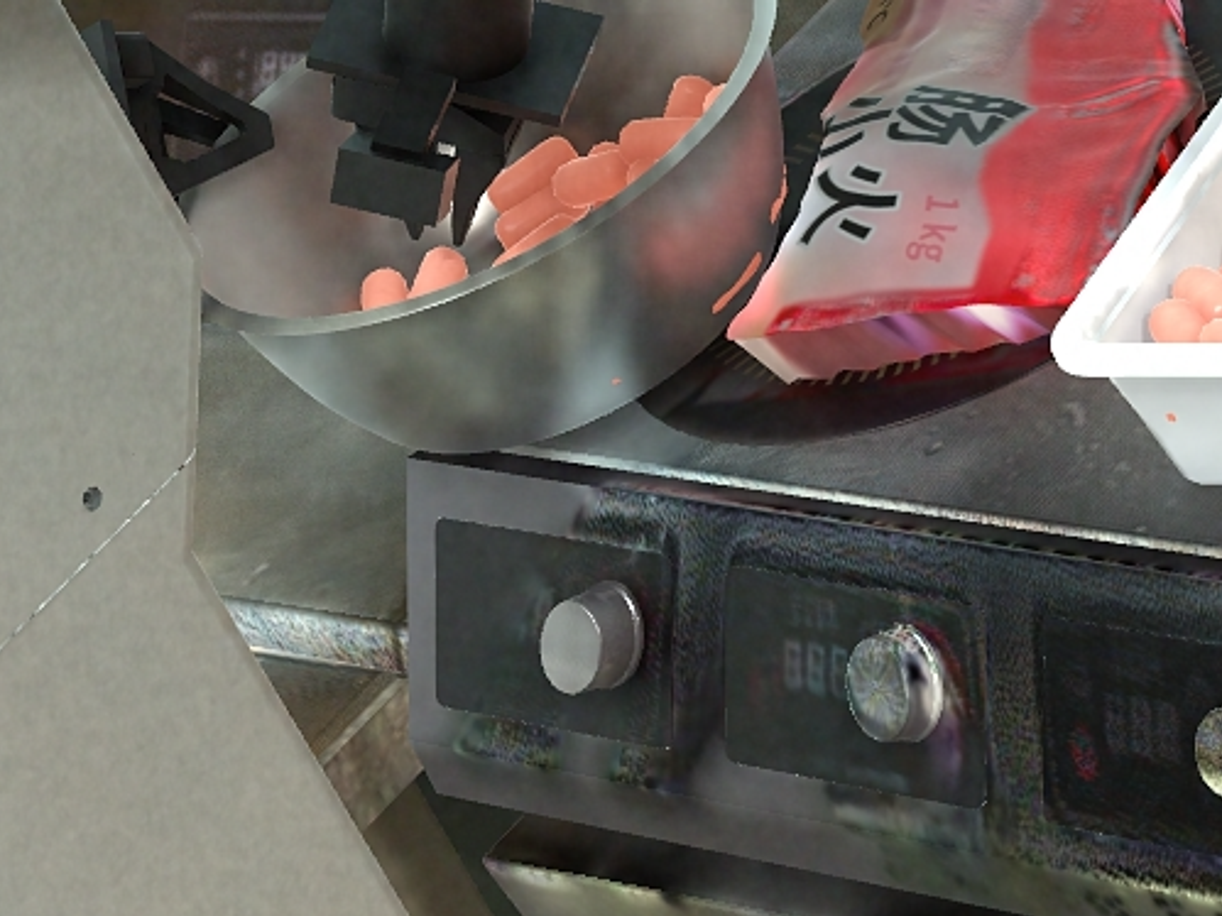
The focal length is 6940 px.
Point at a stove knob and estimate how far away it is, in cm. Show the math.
Position in the image: (887, 706)
Edges: (895, 625), (895, 739)
Size in pixels = 739 - 625 = 114 px
True size ~ 4.2 cm
Distance = focal length * true size / size in pixels = 6940 * 4.2 / 114 = 255.7 cm
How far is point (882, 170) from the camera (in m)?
2.617
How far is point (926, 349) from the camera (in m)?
2.592
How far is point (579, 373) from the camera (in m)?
2.627
